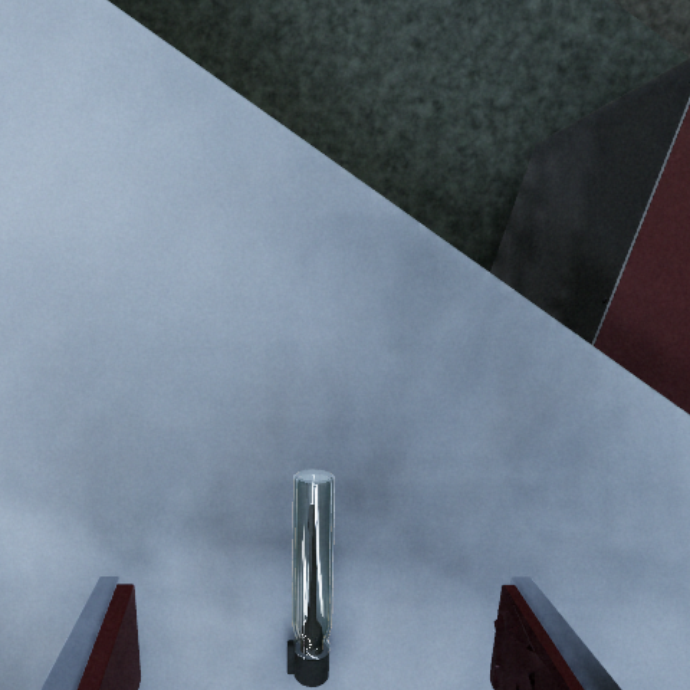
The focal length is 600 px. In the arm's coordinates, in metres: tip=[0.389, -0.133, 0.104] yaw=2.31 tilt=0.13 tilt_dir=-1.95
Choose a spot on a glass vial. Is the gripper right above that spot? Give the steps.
Glass vial: pixel (308, 516)
Where the gripper would land: (311, 585)
Offset right in the image ≈ -0.001 m
Offset up in the image ≈ 0.015 m
Image right, in the arm's axes = (cos(yaw), sin(yaw)) = (cos(2.31), sin(2.31)) = (-0.674, 0.739)
Image up, in the arm's axes = (-sin(yaw), cos(yaw)) = (-0.739, -0.674)
Move = offset right * image right + offset up * image up = -0.001 * (-0.674, 0.739) + 0.015 * (-0.739, -0.674) = (-0.010, -0.011) m
Target = tip + move = (0.389, -0.133) + (-0.010, -0.011) = (0.379, -0.144) m
Length of the move = sqrt((-0.010)^2 + (-0.011)^2) = 0.015 m
Lined up (within 0.02 m)? 0.015 < 0.02, so yes
